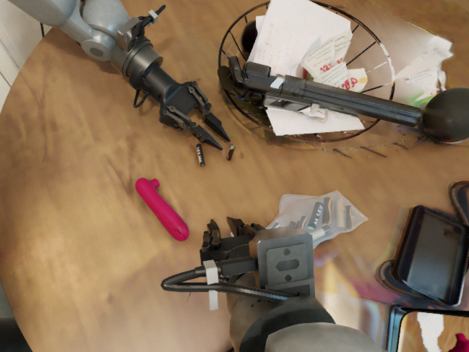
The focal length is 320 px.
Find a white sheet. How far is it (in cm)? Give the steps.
Pixel: (285, 45)
Edge pixels: (261, 24), (344, 57)
Apparent size = √((344 − 261)² + (57 − 24)²) = 89 px
True size ≈ 14.7 cm
Distance from the camera = focal length × true size ÷ apparent size = 320 × 14.7 ÷ 89 = 52.9 cm
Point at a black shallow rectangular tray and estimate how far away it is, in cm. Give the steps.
Pixel: (433, 275)
Edge pixels: (401, 244), (466, 265)
Apparent size = √((466 − 401)² + (265 − 244)²) = 68 px
True size ≈ 10.8 cm
Distance from the camera = focal length × true size ÷ apparent size = 320 × 10.8 ÷ 68 = 50.8 cm
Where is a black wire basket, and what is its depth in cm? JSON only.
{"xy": [313, 139], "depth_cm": 51.1}
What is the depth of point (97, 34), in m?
0.527
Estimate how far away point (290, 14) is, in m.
0.539
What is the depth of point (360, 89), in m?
0.537
